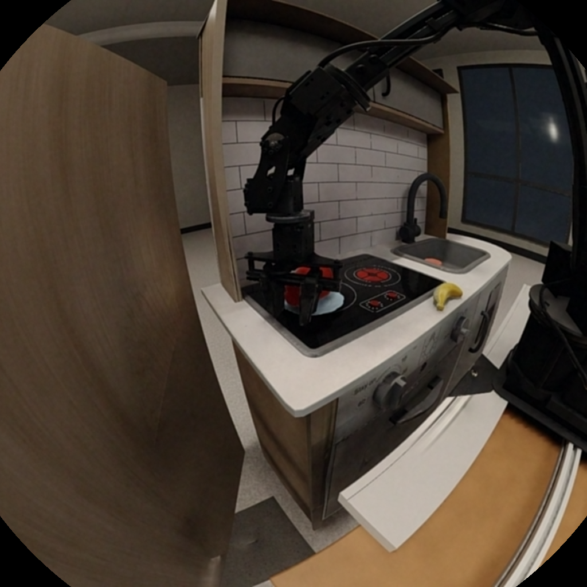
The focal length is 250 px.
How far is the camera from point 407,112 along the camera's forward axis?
41.1 cm

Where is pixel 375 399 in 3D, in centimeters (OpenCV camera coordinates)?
(8.3, 10.7, 23.3)

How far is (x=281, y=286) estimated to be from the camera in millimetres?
265

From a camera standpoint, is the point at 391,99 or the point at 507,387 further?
the point at 391,99

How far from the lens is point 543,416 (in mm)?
139

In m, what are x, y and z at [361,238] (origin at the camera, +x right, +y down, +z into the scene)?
(0.149, -0.120, 0.537)

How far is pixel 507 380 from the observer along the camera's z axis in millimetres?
182

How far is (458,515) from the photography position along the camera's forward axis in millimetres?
109

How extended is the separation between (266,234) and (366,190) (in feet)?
0.81

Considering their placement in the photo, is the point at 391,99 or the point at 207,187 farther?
the point at 391,99

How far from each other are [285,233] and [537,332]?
0.26 m

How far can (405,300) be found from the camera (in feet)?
1.03

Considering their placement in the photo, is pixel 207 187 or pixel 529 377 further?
pixel 207 187

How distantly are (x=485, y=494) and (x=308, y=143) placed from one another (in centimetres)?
32.0

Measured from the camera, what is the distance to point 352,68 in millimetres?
135

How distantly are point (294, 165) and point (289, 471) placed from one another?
511mm

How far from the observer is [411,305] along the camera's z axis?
0.984 ft
